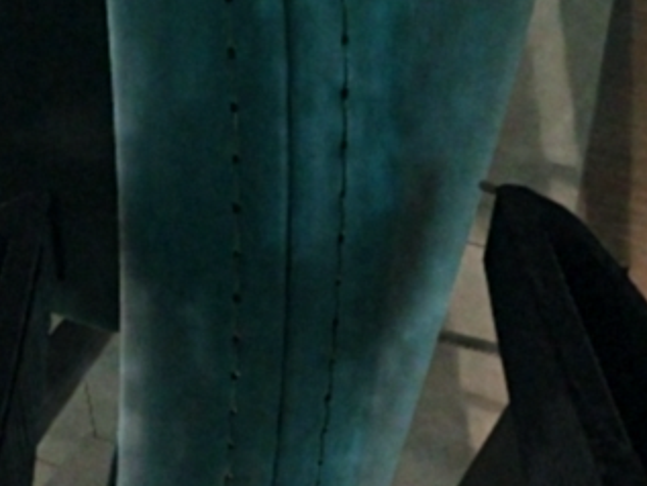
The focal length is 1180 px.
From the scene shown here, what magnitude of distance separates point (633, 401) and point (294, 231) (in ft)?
0.12

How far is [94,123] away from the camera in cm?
40.4

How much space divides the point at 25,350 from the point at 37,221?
19 millimetres

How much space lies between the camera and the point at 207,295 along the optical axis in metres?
0.11

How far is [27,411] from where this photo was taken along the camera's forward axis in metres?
0.10

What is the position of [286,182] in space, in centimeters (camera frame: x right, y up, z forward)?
(-0.3, 0.5, 10.3)

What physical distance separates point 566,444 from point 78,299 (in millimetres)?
400

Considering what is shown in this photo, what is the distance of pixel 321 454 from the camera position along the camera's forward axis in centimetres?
12.2

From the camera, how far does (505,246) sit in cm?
12.3

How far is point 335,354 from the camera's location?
0.376ft

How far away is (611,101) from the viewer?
1.03m

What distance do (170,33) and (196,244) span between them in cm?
1.9

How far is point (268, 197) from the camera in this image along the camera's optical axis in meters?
0.10

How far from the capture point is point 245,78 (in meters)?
0.10

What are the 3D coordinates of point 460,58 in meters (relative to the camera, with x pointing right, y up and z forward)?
(0.015, 0.021, 0.135)

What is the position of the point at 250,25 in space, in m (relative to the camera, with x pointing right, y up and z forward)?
(-0.006, 0.018, 0.097)
